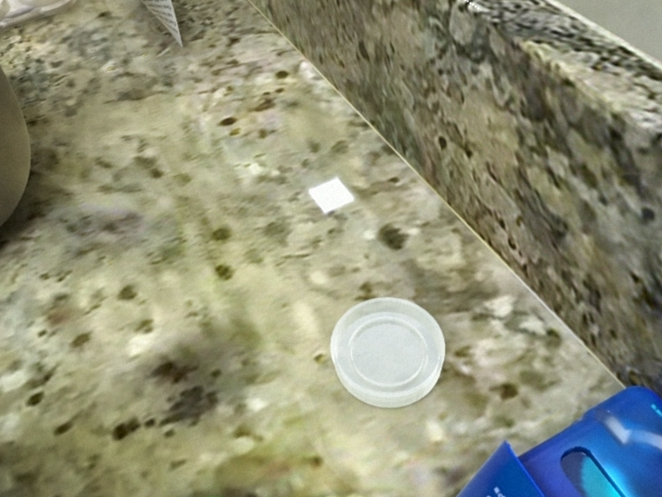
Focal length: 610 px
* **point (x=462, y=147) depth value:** 18.8 cm.
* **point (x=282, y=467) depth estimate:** 16.1 cm.
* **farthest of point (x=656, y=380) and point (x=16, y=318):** Point (x=16, y=318).
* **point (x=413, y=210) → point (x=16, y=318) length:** 13.5 cm.
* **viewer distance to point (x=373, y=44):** 21.2 cm.
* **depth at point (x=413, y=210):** 21.4 cm.
